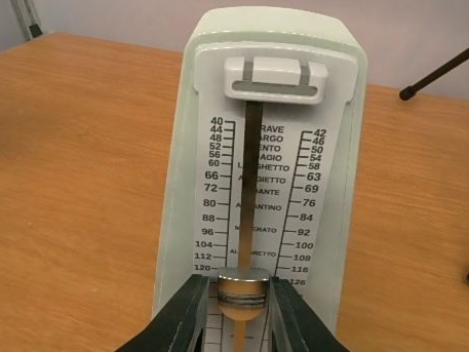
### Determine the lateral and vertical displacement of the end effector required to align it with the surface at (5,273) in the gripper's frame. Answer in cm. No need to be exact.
left 18, down 9

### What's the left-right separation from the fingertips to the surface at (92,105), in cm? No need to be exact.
left 22

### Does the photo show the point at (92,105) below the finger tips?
no

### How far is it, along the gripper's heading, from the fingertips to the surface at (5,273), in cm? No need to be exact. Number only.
10

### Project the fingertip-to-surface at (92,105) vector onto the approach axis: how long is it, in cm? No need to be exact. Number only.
36

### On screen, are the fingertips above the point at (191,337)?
yes

